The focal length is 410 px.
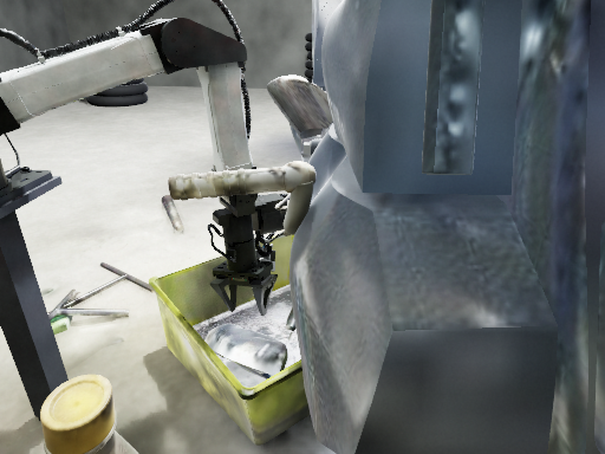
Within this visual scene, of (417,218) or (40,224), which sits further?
(40,224)

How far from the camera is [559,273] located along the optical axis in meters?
0.137

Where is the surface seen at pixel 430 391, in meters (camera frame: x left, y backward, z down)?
(-0.044, -0.141, 0.057)

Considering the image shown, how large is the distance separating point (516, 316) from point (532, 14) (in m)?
0.116

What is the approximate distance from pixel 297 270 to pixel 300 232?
20 millimetres

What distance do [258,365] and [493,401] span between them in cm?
49.8

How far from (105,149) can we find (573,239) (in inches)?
97.30

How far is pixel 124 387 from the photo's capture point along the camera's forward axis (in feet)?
2.465

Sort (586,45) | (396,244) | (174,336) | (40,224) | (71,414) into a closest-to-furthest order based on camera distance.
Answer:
(586,45)
(396,244)
(71,414)
(174,336)
(40,224)

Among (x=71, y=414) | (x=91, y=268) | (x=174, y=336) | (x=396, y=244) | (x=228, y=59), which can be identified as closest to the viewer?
(x=396, y=244)

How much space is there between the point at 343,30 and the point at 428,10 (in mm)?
49

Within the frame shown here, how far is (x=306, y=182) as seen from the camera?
0.676 ft

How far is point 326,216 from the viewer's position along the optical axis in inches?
7.71

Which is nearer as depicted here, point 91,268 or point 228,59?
point 228,59

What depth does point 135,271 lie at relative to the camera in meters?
1.113

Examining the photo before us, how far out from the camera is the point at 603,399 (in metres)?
0.119

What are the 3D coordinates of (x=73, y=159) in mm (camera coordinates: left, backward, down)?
(1170, -2079, -348)

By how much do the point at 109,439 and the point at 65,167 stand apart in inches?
78.34

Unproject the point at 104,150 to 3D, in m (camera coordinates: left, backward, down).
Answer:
(1.089, -2.235, -0.419)

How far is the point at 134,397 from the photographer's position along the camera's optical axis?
73.0 cm

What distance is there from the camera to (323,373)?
0.598ft

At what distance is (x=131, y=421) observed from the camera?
686mm

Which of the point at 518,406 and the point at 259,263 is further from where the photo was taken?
the point at 259,263
